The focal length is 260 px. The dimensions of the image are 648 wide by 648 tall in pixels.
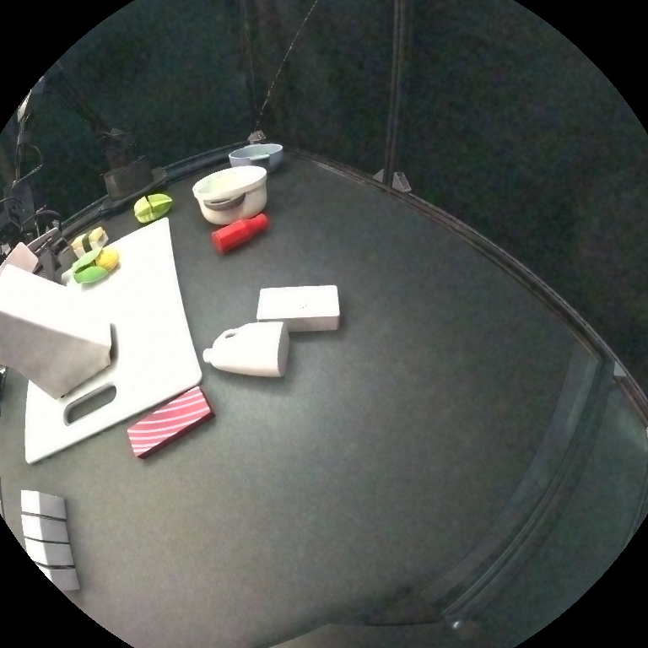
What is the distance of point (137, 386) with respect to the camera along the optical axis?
0.184 meters

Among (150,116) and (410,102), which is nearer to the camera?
(410,102)

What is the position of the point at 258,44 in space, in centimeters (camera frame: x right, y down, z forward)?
(-19.0, -81.1, 41.3)

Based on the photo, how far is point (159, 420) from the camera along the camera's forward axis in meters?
0.162

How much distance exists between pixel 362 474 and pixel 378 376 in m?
0.078

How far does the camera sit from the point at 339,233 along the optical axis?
32.6cm

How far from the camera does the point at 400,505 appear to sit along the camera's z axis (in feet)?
0.454

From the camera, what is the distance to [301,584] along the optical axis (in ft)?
0.343

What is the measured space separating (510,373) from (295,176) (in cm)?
49.7

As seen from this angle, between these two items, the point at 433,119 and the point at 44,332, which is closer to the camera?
the point at 44,332

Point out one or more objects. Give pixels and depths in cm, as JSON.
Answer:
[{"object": "knife block", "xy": [39, 311], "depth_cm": 12.3}, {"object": "white toy jug", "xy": [271, 342], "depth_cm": 18.5}, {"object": "red bottle", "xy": [248, 227], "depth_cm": 29.8}, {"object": "white toy pot", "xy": [243, 197], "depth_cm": 31.1}]

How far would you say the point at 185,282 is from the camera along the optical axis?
0.273 metres

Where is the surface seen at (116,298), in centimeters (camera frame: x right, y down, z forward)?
(-26.2, -3.3, 25.3)

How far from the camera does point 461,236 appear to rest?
322 millimetres

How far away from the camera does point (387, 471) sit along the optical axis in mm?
154

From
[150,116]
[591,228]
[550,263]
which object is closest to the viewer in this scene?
[591,228]

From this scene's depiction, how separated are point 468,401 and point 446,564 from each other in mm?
131

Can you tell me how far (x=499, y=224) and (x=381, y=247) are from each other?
0.576 feet
